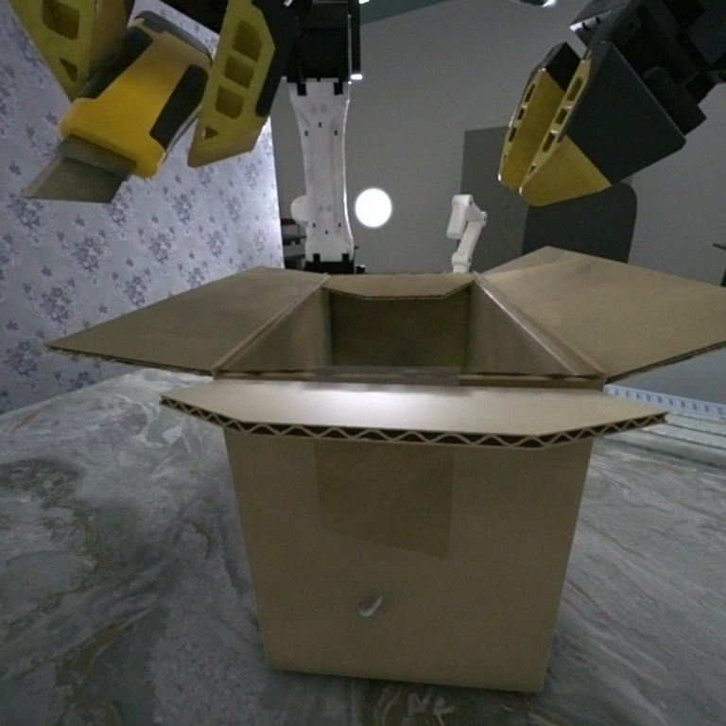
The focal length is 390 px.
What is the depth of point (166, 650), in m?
0.203
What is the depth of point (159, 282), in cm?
68.3
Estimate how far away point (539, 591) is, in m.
0.158
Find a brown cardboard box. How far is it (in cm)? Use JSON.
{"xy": [495, 410], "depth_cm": 8.8}
